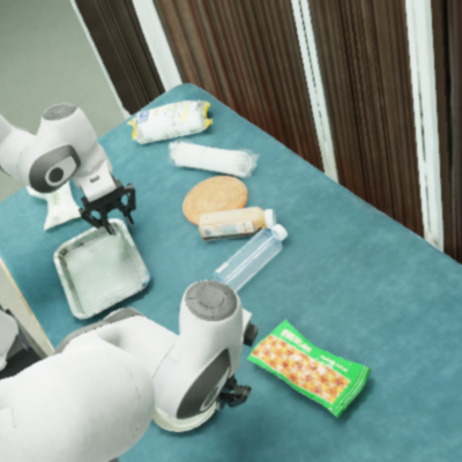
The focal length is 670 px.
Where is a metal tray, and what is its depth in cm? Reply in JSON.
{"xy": [96, 256], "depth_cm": 154.1}
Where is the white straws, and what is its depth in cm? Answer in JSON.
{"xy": [176, 156], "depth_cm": 163.1}
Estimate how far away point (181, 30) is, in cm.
179.7
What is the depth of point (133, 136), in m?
1.766
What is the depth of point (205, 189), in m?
1.570
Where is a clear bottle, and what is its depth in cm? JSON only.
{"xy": [268, 239], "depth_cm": 134.6}
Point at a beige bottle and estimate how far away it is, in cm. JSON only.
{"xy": [240, 228], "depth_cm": 141.7}
